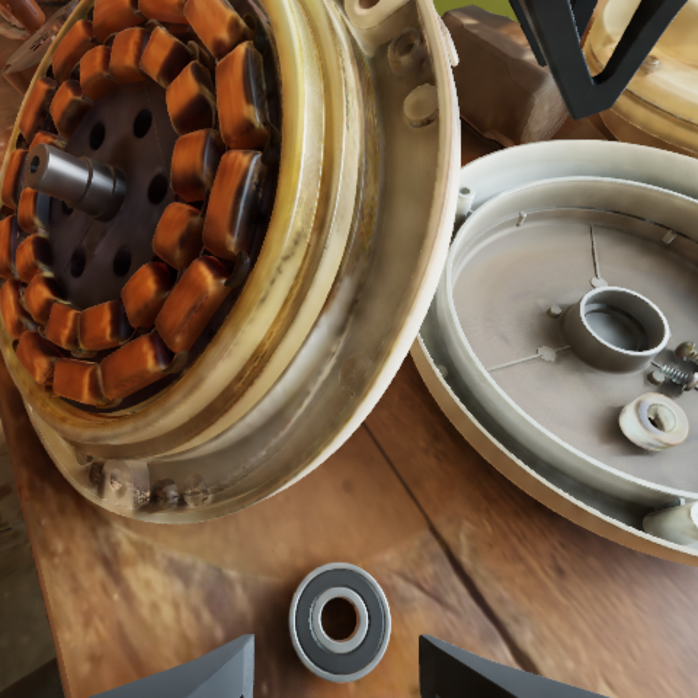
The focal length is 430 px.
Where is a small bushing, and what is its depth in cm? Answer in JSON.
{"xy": [671, 420], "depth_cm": 16.6}
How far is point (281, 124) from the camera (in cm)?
9.4
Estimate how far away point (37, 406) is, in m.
0.134
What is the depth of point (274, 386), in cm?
10.4
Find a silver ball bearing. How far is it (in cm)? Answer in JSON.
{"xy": [368, 649], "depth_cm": 13.0}
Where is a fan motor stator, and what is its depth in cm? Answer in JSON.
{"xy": [185, 236], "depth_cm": 10.0}
